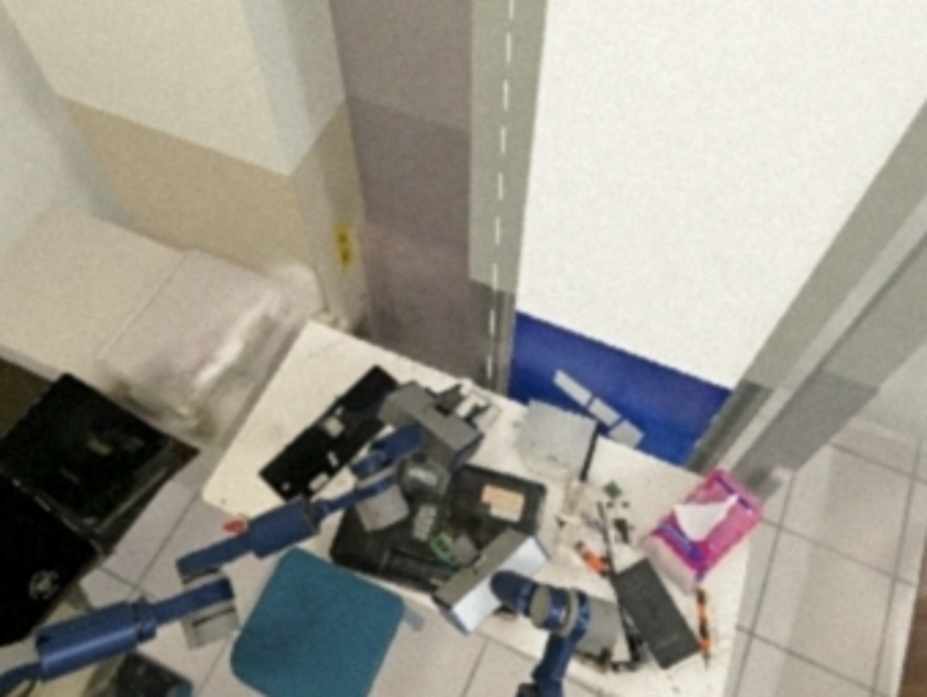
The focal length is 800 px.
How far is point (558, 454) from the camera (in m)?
1.398
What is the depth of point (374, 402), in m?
1.468
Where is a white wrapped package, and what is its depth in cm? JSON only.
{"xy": [226, 303], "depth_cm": 171.3}
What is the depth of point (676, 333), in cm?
114.7
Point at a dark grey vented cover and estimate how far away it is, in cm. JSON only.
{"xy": [678, 638], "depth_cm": 124.1}
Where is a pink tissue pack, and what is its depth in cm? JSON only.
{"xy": [714, 530], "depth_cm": 124.6}
